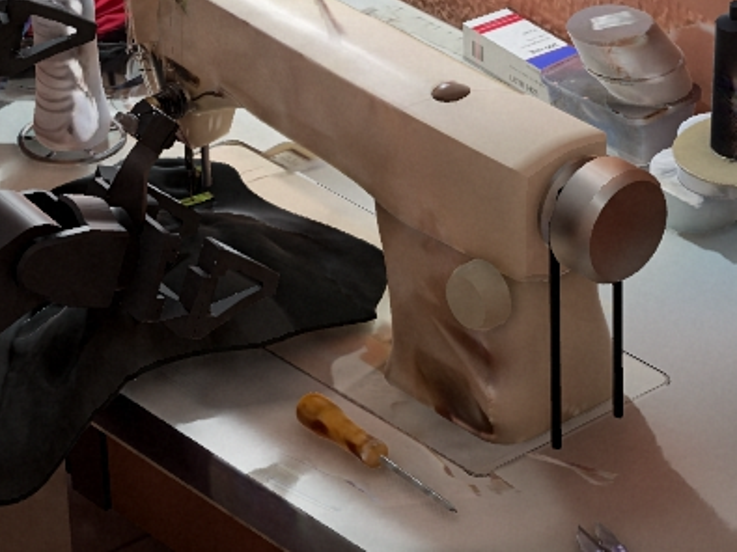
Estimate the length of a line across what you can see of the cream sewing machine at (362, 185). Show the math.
Real size ~ 46.4 cm
Endpoints: (125, 6), (640, 395)
Apparent size = sqrt((640 - 125)**2 + (395 - 6)**2) = 645 px
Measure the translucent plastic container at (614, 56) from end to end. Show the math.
Real size ~ 9.7 cm
Endpoints: (585, 9), (676, 100)
Apparent size = sqrt((676 - 585)**2 + (100 - 9)**2) = 129 px
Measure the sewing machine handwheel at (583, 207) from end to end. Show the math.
Real size ~ 8.5 cm
Endpoints: (544, 188), (658, 245)
Apparent size = sqrt((658 - 544)**2 + (245 - 188)**2) = 127 px
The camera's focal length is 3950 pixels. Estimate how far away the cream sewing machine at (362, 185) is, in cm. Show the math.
Depth = focal length * real size / apparent size = 3950 * 46.4 / 645 = 284.2 cm
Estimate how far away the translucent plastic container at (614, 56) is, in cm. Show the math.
Depth = focal length * real size / apparent size = 3950 * 9.7 / 129 = 297.0 cm
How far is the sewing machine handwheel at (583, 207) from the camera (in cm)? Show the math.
Depth = focal length * real size / apparent size = 3950 * 8.5 / 127 = 264.4 cm
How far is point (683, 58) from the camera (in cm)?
296.6
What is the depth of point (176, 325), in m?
2.643
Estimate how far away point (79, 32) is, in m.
2.980
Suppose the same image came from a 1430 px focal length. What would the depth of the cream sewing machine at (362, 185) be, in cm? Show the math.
Depth = focal length * real size / apparent size = 1430 * 46.4 / 645 = 102.9 cm
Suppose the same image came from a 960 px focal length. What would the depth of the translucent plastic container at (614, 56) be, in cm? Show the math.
Depth = focal length * real size / apparent size = 960 * 9.7 / 129 = 72.2 cm
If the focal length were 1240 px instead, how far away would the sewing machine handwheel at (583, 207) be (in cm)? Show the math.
Depth = focal length * real size / apparent size = 1240 * 8.5 / 127 = 83.0 cm
